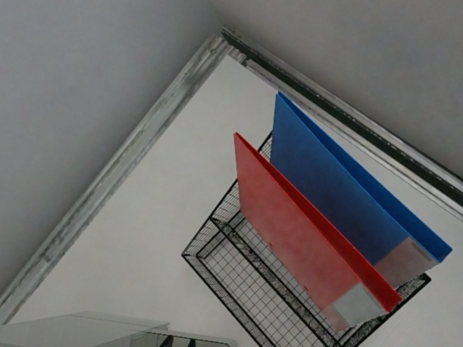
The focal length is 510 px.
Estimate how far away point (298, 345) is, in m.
0.77
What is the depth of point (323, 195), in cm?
62.6
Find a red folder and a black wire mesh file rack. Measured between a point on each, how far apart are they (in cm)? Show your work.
Red folder: pixel (310, 261), depth ≈ 62.5 cm
Black wire mesh file rack: pixel (423, 278), depth ≈ 62.3 cm
Offset in the image plane ≈ 13.8 cm
Depth offset = 62.5 - 62.3 = 0.2 cm
Distance = sqrt(offset in the image plane^2 + depth offset^2) = sqrt(13.8^2 + 0.2^2) = 13.8 cm
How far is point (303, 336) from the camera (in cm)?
81.4
